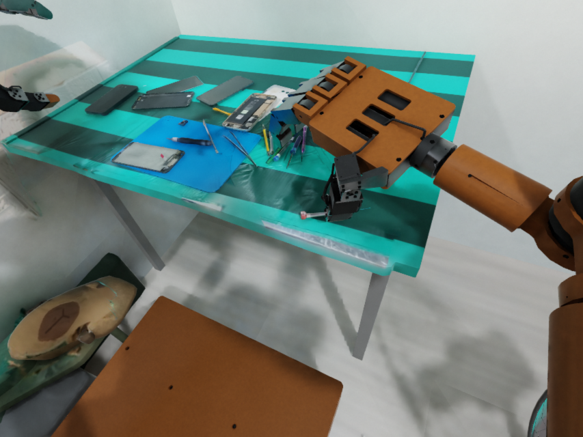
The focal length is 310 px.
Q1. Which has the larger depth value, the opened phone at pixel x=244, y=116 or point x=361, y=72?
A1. the opened phone at pixel x=244, y=116

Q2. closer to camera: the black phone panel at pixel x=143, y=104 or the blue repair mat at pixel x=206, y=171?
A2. the blue repair mat

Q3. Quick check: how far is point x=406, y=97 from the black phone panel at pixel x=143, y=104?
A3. ~69.9 centimeters

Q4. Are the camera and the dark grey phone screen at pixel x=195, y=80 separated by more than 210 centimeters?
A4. no

